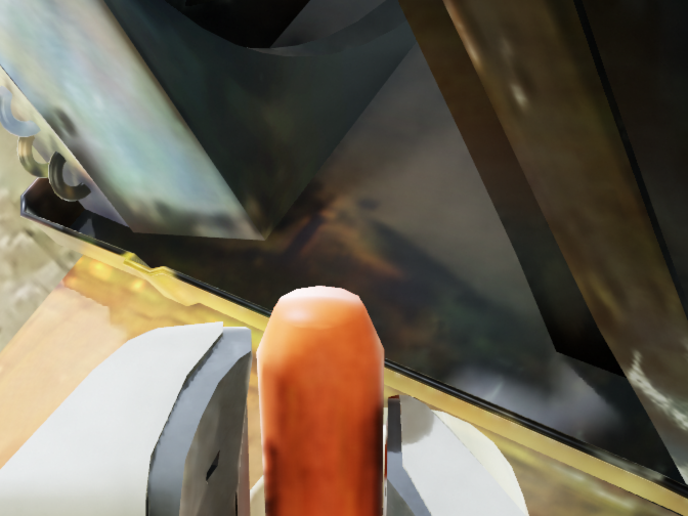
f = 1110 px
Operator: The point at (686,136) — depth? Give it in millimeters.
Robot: 270
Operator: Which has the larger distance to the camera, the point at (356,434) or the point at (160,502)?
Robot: point at (356,434)
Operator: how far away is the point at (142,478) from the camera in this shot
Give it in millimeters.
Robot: 94
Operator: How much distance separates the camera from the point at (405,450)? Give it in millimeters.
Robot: 122
